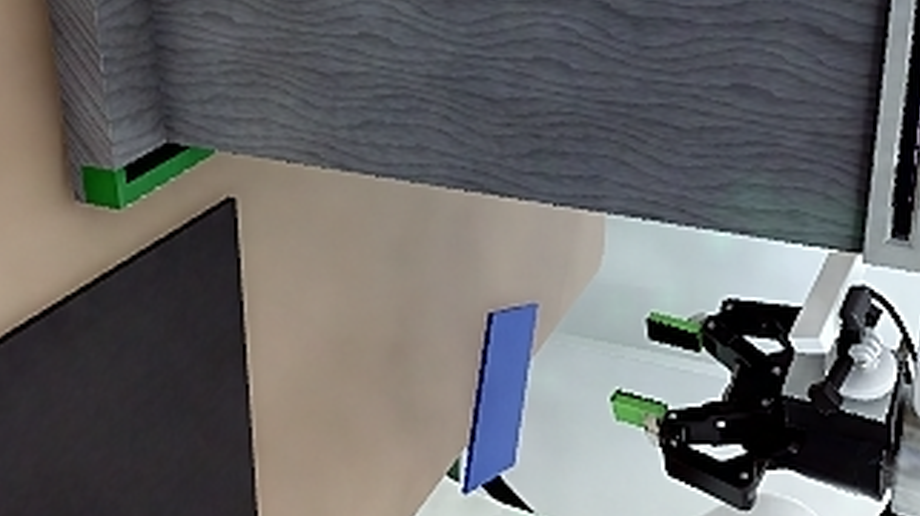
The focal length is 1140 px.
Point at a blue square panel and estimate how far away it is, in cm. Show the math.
Position in the image: (508, 328)
Endpoints: (488, 481), (513, 307)
Apparent size = √((513 − 488)² + (481 − 307)²) = 176 px
Real size ≈ 14.0 cm
Distance from the camera = focal length × real size ÷ apparent size = 1140 × 14.0 ÷ 176 = 90.7 cm
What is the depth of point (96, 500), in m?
0.460
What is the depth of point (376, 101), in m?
0.402
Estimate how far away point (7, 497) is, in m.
0.414
